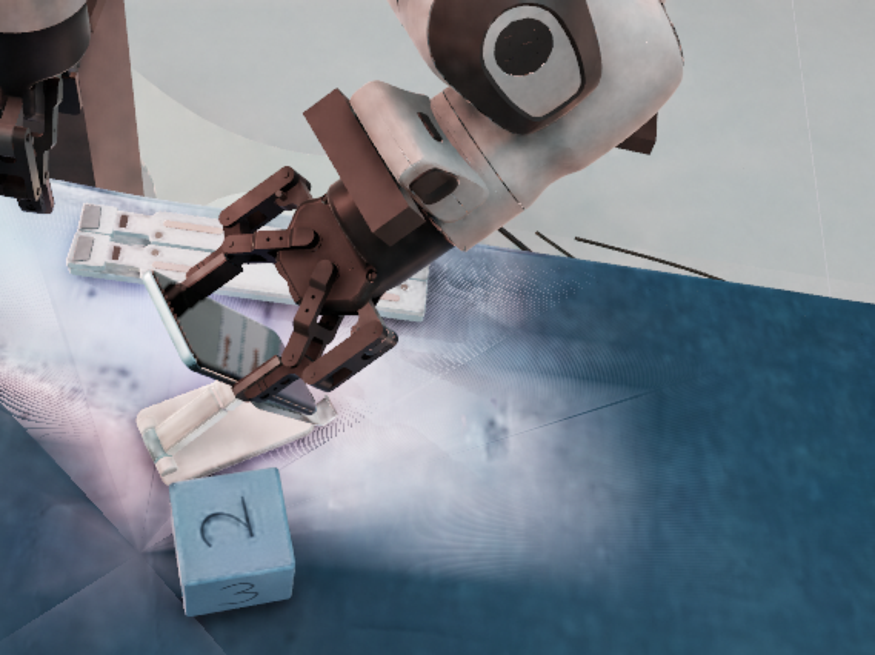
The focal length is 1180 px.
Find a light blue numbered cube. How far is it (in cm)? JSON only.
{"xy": [245, 569], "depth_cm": 74.1}
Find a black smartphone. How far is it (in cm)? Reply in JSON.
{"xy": [229, 355], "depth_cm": 73.8}
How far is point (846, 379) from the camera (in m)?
0.988
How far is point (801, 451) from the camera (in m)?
0.944
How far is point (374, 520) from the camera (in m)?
0.846
